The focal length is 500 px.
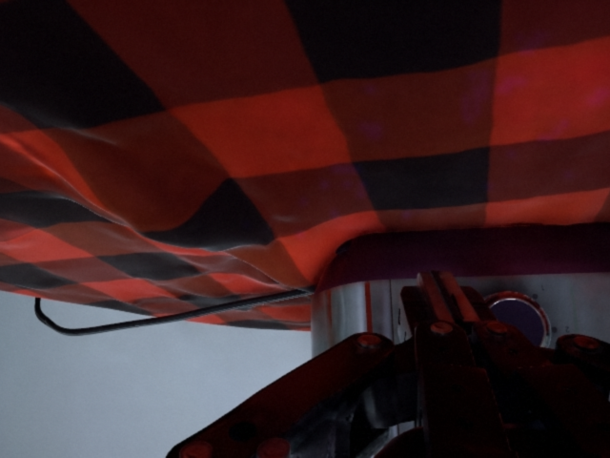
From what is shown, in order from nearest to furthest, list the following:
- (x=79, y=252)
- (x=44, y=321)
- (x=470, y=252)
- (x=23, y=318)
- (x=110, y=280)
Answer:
(x=470, y=252)
(x=79, y=252)
(x=110, y=280)
(x=44, y=321)
(x=23, y=318)

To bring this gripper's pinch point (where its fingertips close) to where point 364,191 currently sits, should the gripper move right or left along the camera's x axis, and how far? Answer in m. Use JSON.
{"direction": "left", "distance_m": 0.021}

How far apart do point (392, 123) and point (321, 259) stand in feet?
0.30

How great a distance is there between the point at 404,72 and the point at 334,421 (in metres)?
0.08

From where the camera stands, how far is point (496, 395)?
107 mm

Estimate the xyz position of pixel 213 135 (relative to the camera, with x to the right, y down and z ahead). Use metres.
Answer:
(-0.026, -0.027, 0.142)

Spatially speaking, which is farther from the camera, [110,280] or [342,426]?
[110,280]

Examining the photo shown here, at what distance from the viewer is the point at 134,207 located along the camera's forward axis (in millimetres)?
151

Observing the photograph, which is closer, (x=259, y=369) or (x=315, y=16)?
(x=315, y=16)

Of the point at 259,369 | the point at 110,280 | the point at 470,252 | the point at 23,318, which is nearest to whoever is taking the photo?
the point at 470,252

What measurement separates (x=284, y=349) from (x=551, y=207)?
0.41 m

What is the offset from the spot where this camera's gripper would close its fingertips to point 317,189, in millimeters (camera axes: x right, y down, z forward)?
(-37, -36, 4)

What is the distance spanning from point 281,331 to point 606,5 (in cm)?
49.6

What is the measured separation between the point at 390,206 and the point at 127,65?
10.7 cm

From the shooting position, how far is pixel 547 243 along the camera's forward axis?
0.635 feet

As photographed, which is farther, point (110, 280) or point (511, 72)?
point (110, 280)

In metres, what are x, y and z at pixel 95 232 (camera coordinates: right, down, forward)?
(-0.090, 0.001, 0.215)

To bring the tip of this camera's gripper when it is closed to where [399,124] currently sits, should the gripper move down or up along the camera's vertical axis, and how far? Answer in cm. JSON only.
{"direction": "up", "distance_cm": 5.1}

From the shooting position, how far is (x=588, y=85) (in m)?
0.12

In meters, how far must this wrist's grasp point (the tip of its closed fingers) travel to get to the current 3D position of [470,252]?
0.04

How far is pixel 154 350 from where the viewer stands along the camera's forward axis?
0.57 m

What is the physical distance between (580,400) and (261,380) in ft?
1.59

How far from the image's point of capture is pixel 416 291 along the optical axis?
153mm

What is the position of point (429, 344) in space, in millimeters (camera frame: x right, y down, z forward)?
(28, 26, 114)

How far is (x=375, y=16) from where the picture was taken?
0.10 m

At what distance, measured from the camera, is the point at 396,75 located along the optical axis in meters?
0.12

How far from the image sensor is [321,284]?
216mm
